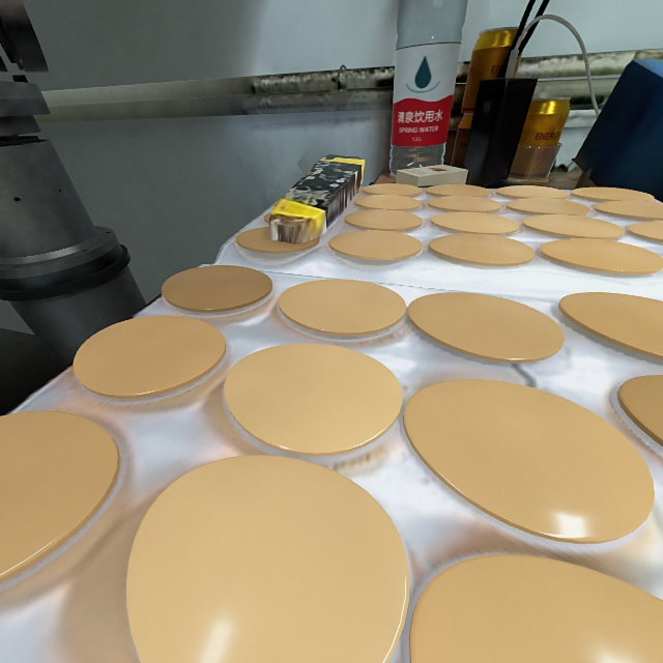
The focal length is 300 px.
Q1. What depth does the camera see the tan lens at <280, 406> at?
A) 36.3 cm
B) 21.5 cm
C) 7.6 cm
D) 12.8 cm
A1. C) 7.6 cm

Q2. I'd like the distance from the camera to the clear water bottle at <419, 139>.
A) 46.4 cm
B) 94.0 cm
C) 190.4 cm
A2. A) 46.4 cm

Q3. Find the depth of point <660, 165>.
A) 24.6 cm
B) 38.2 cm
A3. A) 24.6 cm

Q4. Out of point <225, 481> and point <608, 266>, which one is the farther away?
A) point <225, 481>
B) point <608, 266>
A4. B) point <608, 266>

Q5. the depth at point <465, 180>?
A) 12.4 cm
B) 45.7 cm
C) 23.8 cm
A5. B) 45.7 cm

